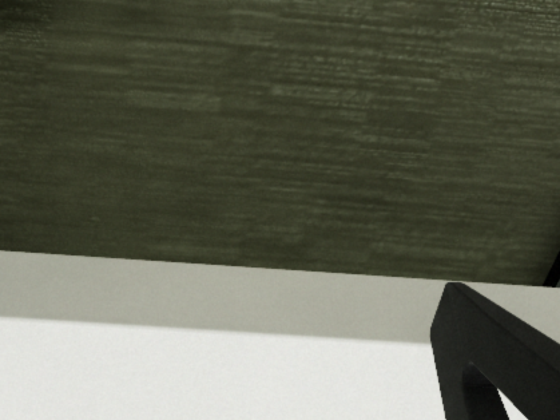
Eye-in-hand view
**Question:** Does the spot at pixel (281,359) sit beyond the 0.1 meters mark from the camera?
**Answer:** Yep

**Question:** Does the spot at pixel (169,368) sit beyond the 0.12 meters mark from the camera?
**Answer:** Yep

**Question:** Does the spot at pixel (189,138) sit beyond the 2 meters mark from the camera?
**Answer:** Nope

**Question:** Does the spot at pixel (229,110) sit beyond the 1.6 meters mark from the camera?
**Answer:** Nope

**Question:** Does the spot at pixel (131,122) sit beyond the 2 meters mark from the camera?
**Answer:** Nope

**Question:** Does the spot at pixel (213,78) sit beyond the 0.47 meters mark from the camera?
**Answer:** Yep

